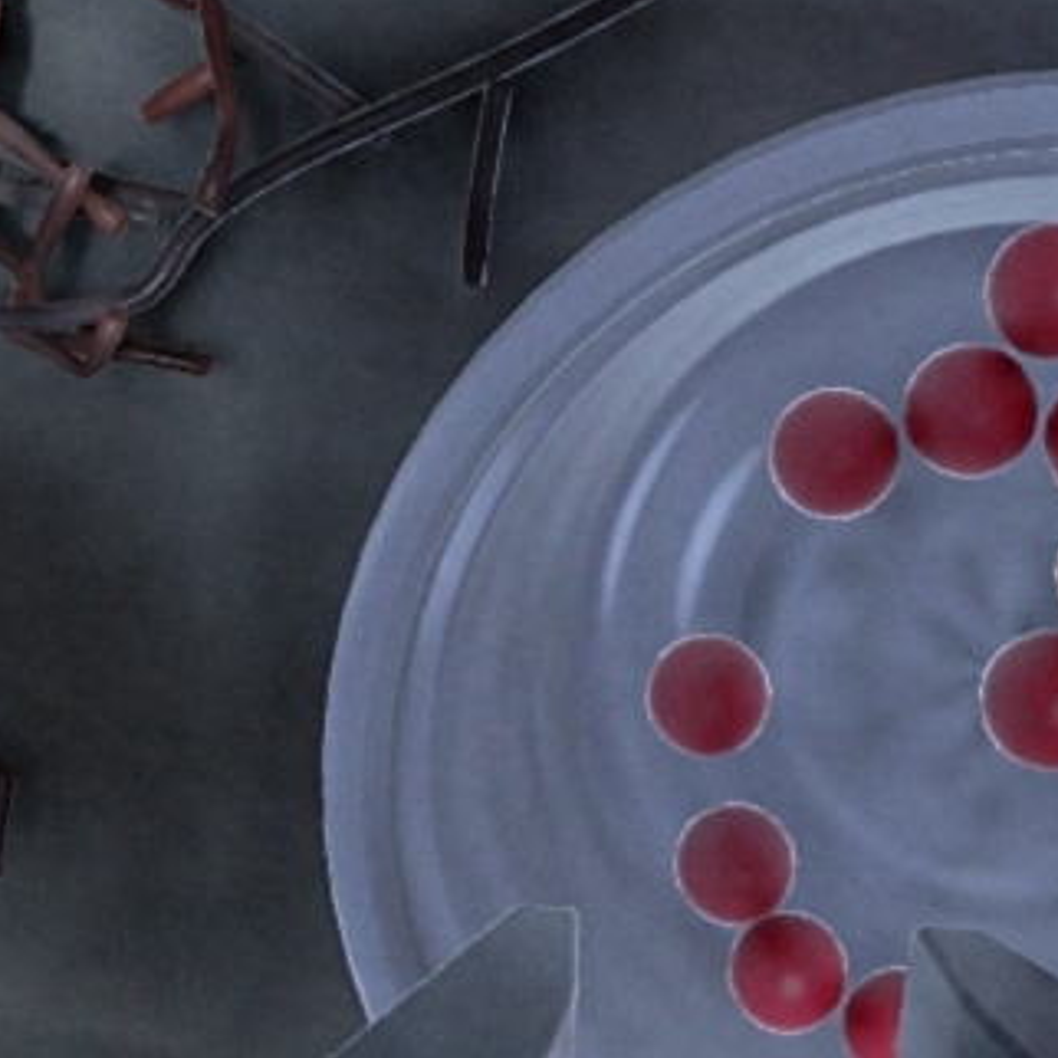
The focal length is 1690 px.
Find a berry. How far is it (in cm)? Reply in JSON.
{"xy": [717, 711], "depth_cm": 17.1}
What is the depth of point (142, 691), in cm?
20.0
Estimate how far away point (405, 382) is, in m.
0.18
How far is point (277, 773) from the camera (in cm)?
20.0
